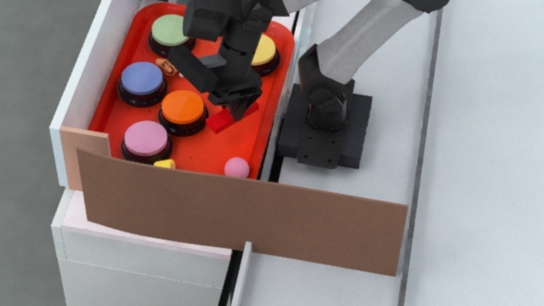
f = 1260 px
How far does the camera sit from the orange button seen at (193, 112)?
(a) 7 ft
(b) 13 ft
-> (a)
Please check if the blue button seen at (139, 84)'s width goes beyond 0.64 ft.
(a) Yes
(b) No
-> (b)
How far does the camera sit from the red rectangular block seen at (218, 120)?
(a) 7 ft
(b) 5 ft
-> (a)
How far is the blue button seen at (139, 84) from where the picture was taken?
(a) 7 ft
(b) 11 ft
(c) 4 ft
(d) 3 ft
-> (a)
